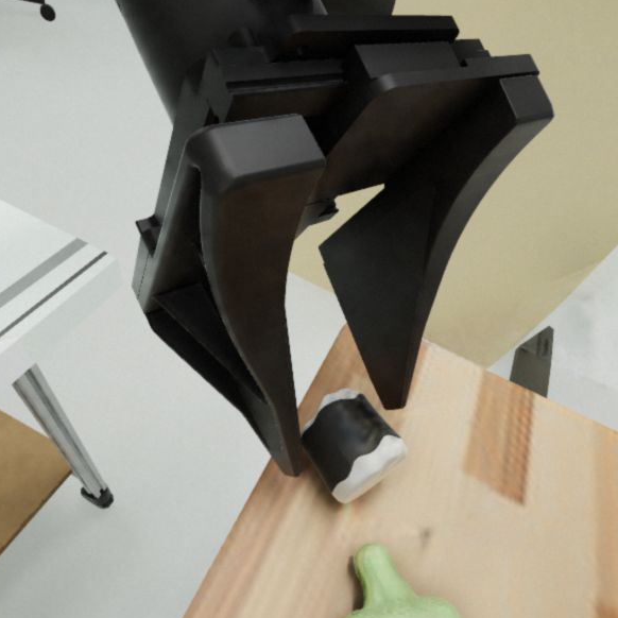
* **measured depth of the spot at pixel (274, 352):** 11.2 cm
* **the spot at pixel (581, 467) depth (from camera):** 19.4 cm
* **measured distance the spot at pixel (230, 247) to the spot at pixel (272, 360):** 4.2 cm
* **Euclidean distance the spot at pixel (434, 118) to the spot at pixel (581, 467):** 17.8 cm
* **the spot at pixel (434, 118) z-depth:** 10.8 cm
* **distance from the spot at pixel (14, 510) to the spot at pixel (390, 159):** 63.1 cm
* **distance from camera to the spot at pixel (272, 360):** 11.2 cm
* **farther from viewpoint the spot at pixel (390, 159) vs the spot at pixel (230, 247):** the spot at pixel (390, 159)
